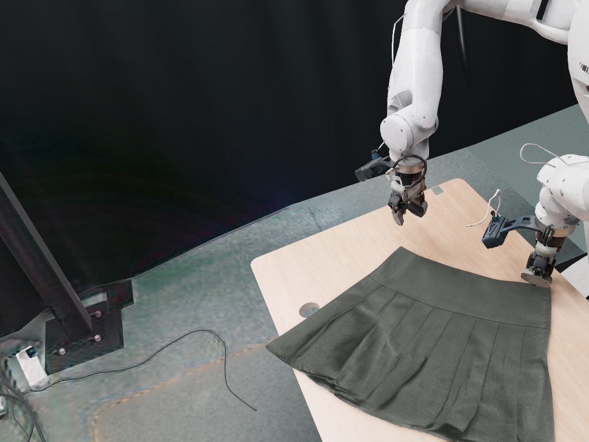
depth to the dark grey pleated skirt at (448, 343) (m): 1.34
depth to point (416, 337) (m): 1.37
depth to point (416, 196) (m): 1.47
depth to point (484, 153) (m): 2.87
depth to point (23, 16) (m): 2.11
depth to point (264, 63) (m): 2.48
